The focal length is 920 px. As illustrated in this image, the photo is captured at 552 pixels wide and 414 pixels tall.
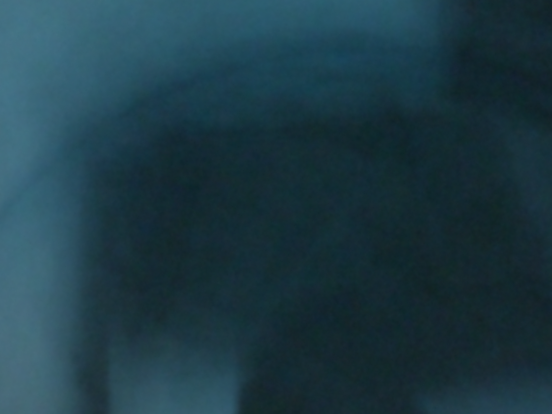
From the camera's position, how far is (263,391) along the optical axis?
4.36 inches

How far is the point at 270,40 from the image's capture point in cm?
11.1

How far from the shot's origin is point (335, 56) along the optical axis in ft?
0.364

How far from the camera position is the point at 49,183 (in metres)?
0.109

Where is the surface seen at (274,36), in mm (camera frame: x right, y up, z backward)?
(0, 21, -111)

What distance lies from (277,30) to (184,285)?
1.28 inches

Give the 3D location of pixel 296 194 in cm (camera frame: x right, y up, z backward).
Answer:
(0.2, 0.2, -11.1)

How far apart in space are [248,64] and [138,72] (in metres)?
0.013

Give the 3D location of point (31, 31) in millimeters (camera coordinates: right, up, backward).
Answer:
(-28, 20, -106)

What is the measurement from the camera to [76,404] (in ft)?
0.358

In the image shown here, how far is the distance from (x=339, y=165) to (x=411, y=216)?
0.036ft

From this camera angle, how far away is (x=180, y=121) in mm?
109

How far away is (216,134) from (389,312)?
0.030 m

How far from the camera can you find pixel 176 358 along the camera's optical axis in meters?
0.110

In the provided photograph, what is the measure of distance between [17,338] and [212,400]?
0.94 inches

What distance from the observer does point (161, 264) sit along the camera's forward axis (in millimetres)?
109

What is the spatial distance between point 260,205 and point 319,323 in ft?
0.052

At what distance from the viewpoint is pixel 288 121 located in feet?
0.362
